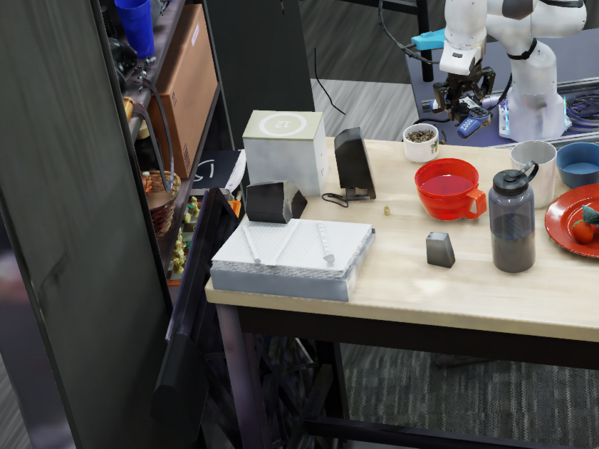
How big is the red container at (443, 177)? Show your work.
Actual span ≈ 13.0 cm
Edges: (418, 197), (478, 184)
Span in pixels = √((478 − 418)² + (197 − 184)²) = 61 px
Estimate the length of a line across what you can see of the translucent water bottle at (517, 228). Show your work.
Actual span ≈ 8.9 cm
Edges: (490, 230), (534, 228)
Span in pixels = √((534 − 490)² + (230 − 228)²) = 44 px
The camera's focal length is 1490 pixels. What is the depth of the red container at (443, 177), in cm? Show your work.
Depth = focal length × actual span ÷ span in pixels = 1490 × 13.0 ÷ 61 = 317.5 cm
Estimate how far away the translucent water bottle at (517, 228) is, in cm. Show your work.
Depth = focal length × actual span ÷ span in pixels = 1490 × 8.9 ÷ 44 = 301.4 cm
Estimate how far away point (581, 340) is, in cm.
288.6
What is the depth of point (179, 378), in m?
3.26
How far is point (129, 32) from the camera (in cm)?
356.5
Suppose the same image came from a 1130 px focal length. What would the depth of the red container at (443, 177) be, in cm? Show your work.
Depth = focal length × actual span ÷ span in pixels = 1130 × 13.0 ÷ 61 = 240.8 cm
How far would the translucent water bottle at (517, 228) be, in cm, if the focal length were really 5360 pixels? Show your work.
Depth = focal length × actual span ÷ span in pixels = 5360 × 8.9 ÷ 44 = 1084.2 cm
